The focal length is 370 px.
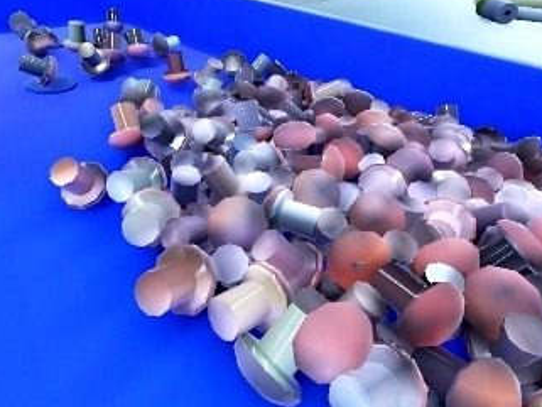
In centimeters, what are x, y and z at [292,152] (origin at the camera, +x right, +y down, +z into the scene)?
(0.6, -1.5, 10.5)

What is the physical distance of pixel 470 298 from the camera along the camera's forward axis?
6.8cm

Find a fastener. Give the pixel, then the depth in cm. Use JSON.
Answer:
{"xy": [43, 48], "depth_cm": 15.4}

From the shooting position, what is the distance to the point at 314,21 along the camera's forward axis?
16.3 centimetres

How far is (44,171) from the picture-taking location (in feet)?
0.311

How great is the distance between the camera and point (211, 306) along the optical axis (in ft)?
0.196

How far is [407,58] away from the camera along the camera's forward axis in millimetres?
147

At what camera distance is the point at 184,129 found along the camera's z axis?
0.094 meters

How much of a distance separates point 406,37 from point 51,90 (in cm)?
13.9

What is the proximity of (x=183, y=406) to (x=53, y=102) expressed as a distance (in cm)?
11.7

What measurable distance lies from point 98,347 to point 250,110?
0.068 meters

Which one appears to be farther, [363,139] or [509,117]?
[509,117]

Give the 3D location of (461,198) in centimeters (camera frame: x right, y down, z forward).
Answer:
(4.3, -0.2, 9.0)

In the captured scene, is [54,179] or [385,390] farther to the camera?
[54,179]

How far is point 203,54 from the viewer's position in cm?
19.4

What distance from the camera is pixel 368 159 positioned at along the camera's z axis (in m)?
0.102

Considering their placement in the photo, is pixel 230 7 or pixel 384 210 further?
pixel 230 7

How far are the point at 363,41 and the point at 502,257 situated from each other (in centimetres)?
10.9
